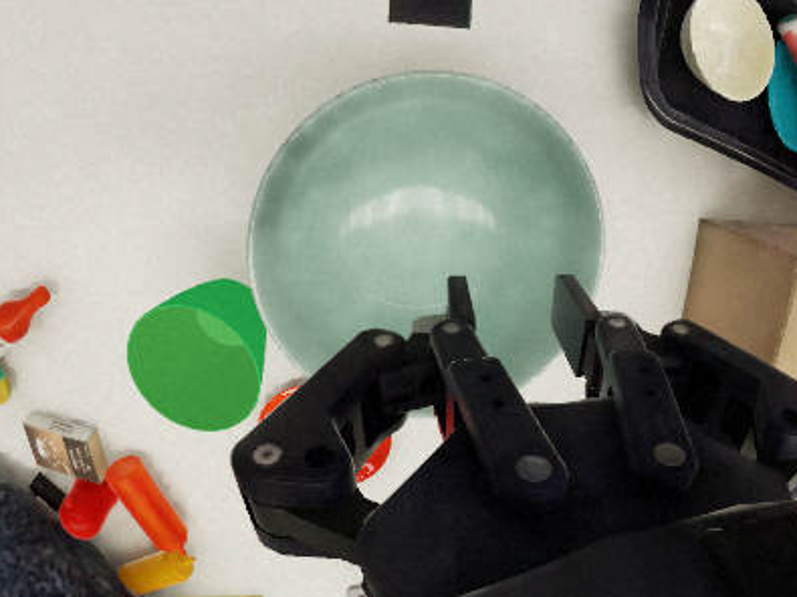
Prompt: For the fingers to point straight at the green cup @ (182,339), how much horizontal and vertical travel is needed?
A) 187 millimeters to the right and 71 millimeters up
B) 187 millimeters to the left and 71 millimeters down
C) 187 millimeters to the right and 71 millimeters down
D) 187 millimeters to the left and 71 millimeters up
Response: B) 187 millimeters to the left and 71 millimeters down

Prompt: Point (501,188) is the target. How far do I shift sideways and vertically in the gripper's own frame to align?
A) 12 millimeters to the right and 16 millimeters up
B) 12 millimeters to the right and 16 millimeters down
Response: A) 12 millimeters to the right and 16 millimeters up

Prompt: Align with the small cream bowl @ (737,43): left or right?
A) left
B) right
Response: B) right

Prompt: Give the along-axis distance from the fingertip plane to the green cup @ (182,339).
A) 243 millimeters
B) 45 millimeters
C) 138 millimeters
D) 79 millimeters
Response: D) 79 millimeters

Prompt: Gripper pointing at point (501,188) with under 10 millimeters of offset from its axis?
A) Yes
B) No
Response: B) No

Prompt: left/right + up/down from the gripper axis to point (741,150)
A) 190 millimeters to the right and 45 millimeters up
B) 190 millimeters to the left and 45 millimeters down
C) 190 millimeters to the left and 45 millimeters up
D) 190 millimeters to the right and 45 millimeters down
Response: A) 190 millimeters to the right and 45 millimeters up

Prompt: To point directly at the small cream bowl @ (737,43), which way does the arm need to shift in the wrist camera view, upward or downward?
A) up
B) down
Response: A) up

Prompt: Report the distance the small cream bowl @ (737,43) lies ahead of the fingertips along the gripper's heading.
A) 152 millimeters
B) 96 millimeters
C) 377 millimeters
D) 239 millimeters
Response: A) 152 millimeters

